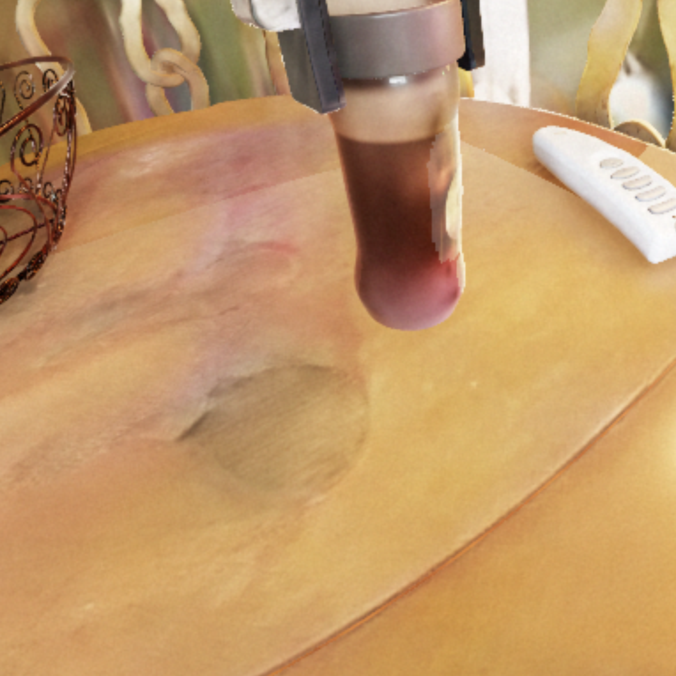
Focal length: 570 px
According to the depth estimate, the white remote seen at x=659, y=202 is 0.283 meters from the camera.
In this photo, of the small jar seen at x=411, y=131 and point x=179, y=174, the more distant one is point x=179, y=174.
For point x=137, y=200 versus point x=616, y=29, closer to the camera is point x=137, y=200.
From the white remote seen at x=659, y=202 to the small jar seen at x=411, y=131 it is 0.201 meters.
